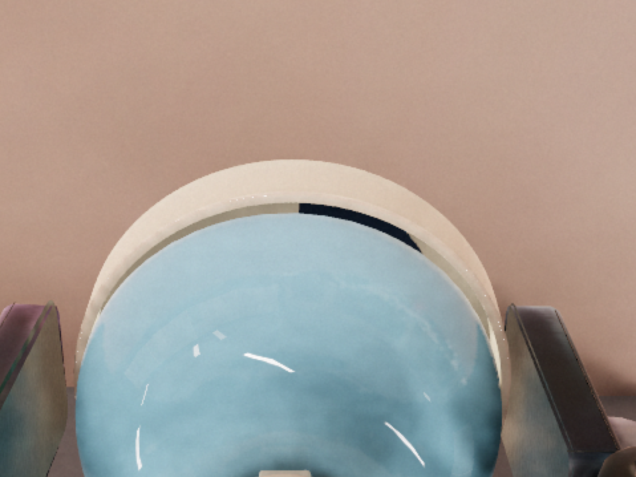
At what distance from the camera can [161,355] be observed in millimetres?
115

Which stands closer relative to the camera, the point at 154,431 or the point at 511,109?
the point at 154,431

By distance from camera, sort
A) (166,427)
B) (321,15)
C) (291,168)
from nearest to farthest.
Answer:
(166,427) < (291,168) < (321,15)

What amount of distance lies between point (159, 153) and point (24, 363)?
19.8cm

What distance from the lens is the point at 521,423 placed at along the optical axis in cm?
13.4

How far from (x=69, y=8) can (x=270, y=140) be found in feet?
0.248

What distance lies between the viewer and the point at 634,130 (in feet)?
1.046

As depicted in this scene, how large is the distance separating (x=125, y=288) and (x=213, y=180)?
21 millimetres

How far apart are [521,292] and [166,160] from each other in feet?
0.438

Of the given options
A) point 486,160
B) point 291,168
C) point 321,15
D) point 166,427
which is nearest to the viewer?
point 166,427

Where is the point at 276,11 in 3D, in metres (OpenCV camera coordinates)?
(-0.013, -0.071, 0.300)

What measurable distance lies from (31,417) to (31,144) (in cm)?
20.3

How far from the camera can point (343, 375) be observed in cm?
11.2

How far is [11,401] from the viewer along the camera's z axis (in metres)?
0.121

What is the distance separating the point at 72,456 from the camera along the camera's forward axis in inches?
12.42

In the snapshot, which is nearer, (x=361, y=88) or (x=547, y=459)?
(x=547, y=459)

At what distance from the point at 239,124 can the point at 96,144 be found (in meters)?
0.048

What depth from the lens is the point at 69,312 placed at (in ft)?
1.124

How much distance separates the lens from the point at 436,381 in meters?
0.117

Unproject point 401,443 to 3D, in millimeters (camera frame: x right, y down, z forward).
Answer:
(10, 25, 115)

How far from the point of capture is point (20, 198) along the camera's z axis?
1.064ft

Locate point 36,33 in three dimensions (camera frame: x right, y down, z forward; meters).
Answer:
(-0.089, -0.065, 0.302)

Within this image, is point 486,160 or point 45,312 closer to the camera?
point 45,312
